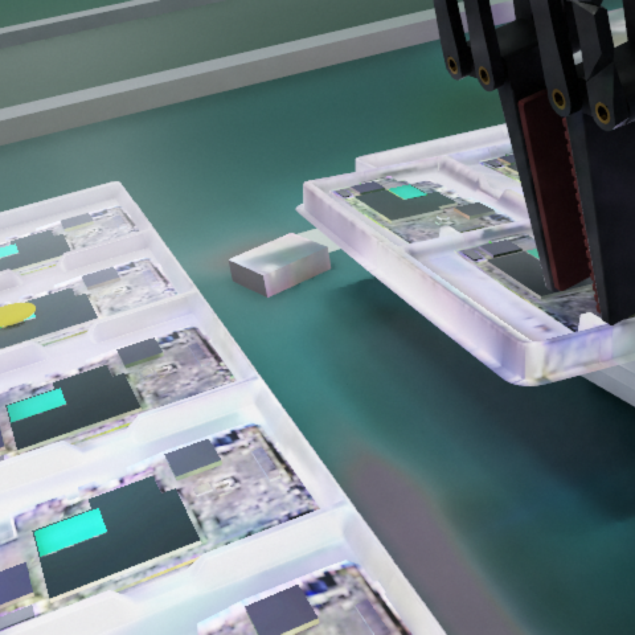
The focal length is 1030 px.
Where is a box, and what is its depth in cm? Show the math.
Position in the image: (269, 266)
Endpoints: (237, 283), (324, 246)
Size in the image = √((324 − 237)² + (283 − 246)²) = 95 px
Real size ≈ 5.5 cm
Distance from the camera = focal length × real size ÷ size in the image = 1030 × 5.5 ÷ 95 = 59.6 cm
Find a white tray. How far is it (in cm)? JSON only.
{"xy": [516, 340], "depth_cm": 34.9}
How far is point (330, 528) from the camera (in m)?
0.281
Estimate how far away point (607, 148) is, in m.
0.296
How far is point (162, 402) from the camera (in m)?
0.355
